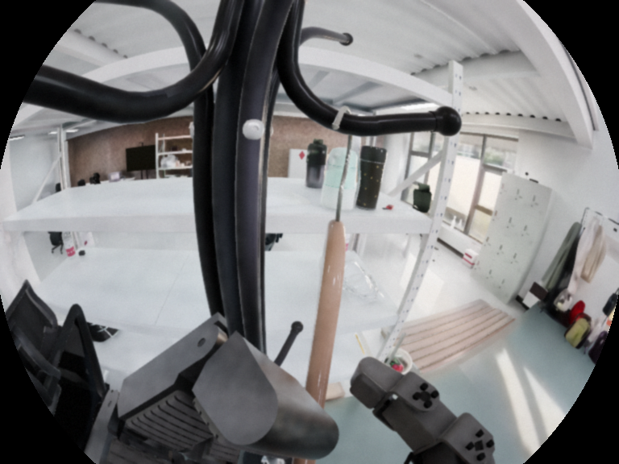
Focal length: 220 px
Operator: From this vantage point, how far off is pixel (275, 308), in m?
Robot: Approx. 0.816 m.
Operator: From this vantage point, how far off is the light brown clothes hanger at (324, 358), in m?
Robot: Approx. 0.103 m.
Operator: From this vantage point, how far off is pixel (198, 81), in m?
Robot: Approx. 0.070 m.
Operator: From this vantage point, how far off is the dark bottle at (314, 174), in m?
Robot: Approx. 0.857 m.
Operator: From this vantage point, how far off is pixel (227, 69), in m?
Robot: Approx. 0.088 m.
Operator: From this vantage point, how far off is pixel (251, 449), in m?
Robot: Approx. 0.024 m.
